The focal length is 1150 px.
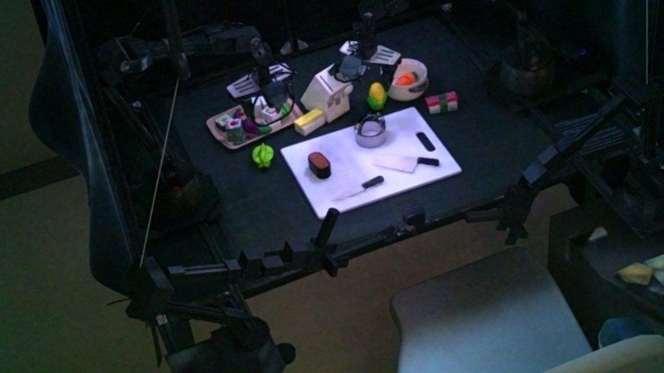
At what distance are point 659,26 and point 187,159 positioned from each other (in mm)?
1153

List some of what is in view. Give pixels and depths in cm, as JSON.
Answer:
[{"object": "toy cleaver", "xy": [403, 162], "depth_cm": 273.3}, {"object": "toy paring knife", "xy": [349, 193], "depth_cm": 267.0}, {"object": "yellow block", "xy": [313, 115], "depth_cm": 286.1}, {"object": "white cutting board", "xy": [345, 149], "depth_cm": 279.4}]

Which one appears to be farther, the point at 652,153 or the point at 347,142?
the point at 347,142

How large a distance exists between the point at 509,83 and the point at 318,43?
562 millimetres

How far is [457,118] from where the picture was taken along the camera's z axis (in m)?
2.856

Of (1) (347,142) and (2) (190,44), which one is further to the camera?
(1) (347,142)

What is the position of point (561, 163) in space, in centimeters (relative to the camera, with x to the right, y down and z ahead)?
(46.2, -4.6, 231.1)

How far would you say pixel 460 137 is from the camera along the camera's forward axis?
2800 millimetres

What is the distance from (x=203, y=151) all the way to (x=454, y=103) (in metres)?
0.636

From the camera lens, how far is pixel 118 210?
225.4cm

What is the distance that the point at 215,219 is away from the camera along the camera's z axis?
266.2cm

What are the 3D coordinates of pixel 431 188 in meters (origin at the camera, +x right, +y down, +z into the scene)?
(0.231, 0.005, 2.672)

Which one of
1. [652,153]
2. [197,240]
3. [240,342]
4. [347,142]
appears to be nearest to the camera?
[240,342]

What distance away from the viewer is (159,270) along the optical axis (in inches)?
81.80

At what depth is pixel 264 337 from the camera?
7.436 feet

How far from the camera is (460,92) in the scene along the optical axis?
2.933m

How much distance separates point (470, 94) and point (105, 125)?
113.5cm

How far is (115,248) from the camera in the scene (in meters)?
2.177
